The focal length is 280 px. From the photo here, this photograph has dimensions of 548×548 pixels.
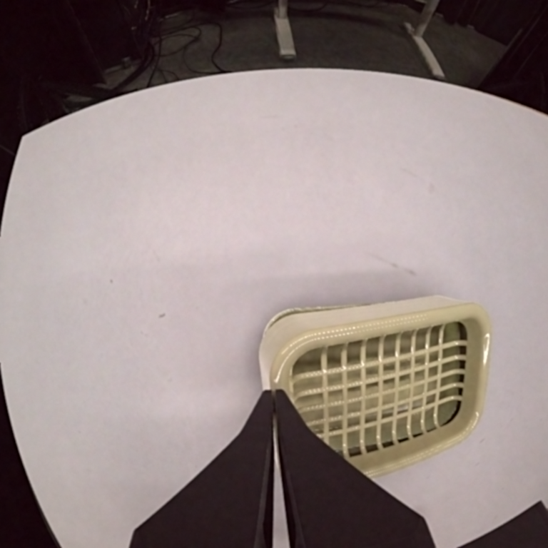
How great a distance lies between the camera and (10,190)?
0.584ft

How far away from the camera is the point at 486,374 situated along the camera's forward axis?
0.117m

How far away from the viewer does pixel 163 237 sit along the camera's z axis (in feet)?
0.565

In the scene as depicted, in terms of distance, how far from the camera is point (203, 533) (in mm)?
29

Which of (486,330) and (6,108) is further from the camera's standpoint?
(6,108)

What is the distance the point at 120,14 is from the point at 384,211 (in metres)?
1.282

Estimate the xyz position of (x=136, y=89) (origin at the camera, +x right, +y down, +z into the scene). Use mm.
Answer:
(-555, -745, 869)

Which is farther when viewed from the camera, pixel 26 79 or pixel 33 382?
pixel 26 79

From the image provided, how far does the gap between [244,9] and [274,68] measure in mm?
600

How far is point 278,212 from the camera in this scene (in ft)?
0.576

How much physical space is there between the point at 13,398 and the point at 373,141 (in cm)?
36.5

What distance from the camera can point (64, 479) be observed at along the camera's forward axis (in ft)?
0.464

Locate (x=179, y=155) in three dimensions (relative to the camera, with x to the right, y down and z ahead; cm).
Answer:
(-6.8, -8.5, 18.1)

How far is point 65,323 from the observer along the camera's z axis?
0.162m

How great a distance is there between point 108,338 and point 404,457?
19.3 centimetres

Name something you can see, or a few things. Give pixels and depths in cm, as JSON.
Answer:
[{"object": "light green soap dish", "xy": [295, 330], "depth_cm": 11.2}]

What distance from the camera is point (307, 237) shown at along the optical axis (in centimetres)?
17.3

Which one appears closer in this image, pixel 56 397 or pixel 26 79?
pixel 56 397
